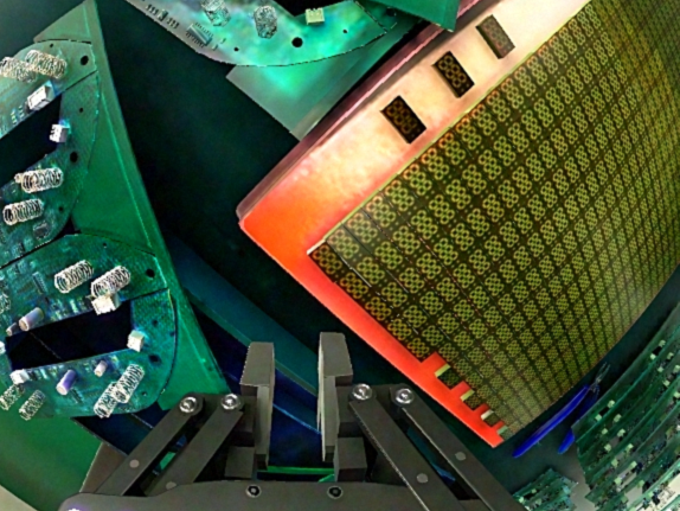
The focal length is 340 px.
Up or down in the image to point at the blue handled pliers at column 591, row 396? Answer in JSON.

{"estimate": "down"}

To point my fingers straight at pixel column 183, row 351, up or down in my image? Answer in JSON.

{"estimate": "down"}

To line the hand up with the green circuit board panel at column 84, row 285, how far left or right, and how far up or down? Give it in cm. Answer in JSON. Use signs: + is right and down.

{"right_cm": -9.7, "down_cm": -0.6}

